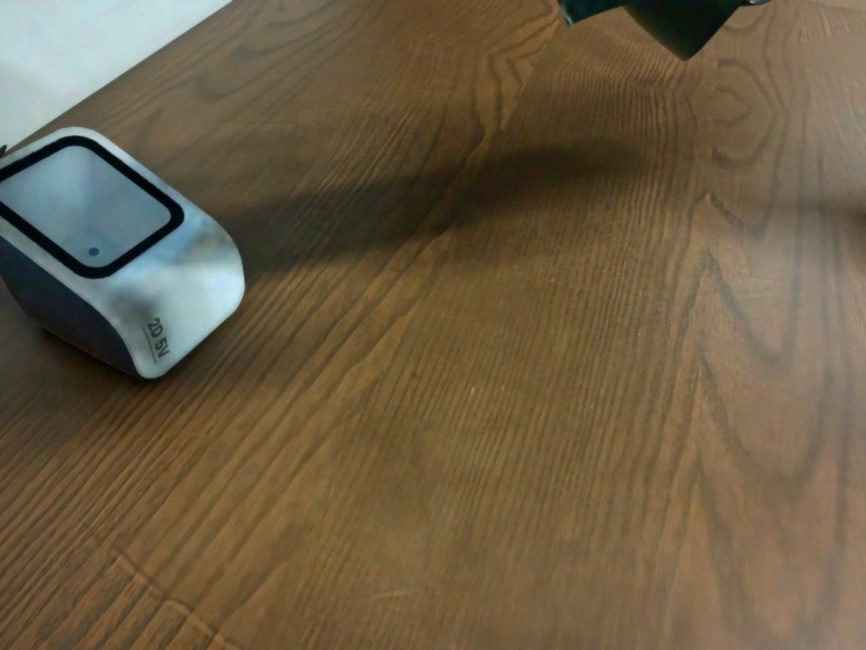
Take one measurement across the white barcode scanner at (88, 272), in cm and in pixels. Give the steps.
True size ≈ 10.7 cm
Opposite edges: (46, 329), (160, 178)
Size in the image = √((160 − 46)² + (329 − 178)²) = 189 px
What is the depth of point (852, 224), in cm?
55.2
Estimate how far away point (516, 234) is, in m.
0.514
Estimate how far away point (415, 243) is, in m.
0.498
